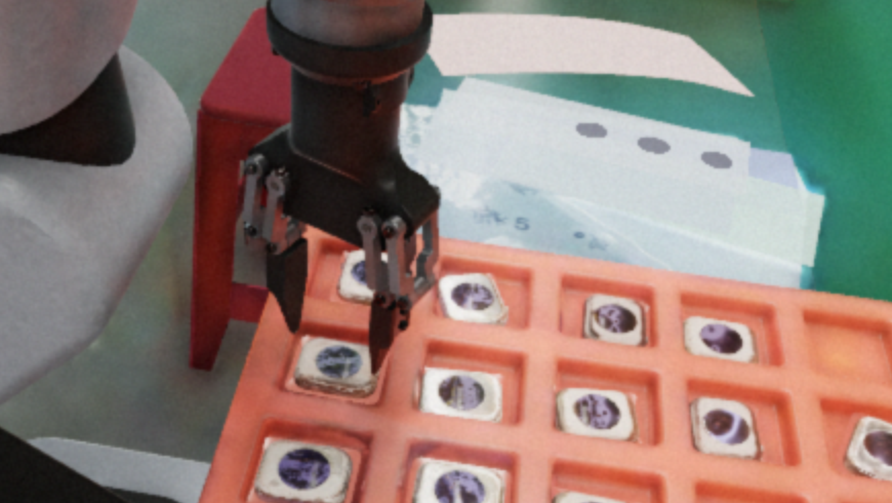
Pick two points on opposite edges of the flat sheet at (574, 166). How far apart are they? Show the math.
Actual span ≈ 23.3 cm
Edge pixels: (426, 129), (733, 206)
Apparent span = √((733 − 426)² + (206 − 129)²) = 317 px
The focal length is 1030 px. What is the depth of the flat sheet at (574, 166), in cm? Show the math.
Depth = focal length × actual span / apparent span = 1030 × 23.3 / 317 = 75.7 cm
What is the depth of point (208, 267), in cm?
148.1
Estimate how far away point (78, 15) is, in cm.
47.3
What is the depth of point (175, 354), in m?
1.631
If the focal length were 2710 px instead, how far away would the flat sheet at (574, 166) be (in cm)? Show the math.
Depth = focal length × actual span / apparent span = 2710 × 23.3 / 317 = 199.2 cm
